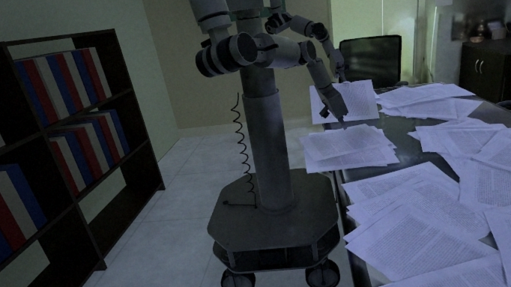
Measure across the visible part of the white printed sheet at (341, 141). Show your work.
True size ≈ 29.5 cm
Opposite edges: (305, 149), (378, 133)
Size in pixels = sqrt((378 - 305)^2 + (149 - 133)^2) = 75 px
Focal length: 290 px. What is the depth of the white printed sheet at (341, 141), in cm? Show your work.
Distance from the camera = focal length * true size / size in pixels = 290 * 29.5 / 75 = 114.1 cm
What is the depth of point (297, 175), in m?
1.59
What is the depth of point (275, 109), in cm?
117.9
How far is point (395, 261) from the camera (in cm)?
57.5
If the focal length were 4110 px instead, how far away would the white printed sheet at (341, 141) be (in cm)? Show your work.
Distance from the camera = focal length * true size / size in pixels = 4110 * 29.5 / 75 = 1616.6 cm
